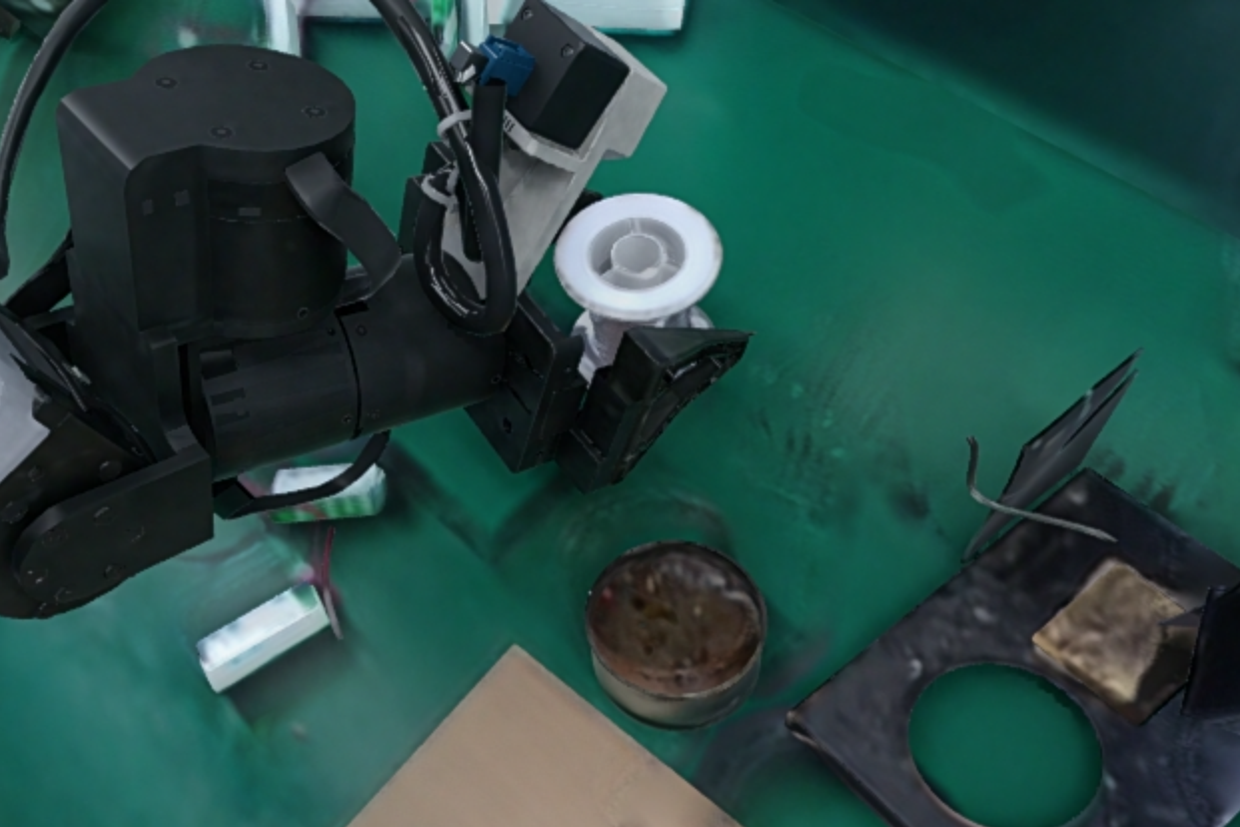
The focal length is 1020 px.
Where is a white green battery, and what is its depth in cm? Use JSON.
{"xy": [306, 610], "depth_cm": 39.2}
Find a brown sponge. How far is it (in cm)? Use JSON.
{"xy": [1105, 642], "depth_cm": 35.9}
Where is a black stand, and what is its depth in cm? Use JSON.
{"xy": [863, 718], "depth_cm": 35.4}
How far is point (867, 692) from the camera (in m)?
0.358
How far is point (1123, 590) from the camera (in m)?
0.368
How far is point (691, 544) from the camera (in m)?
0.377
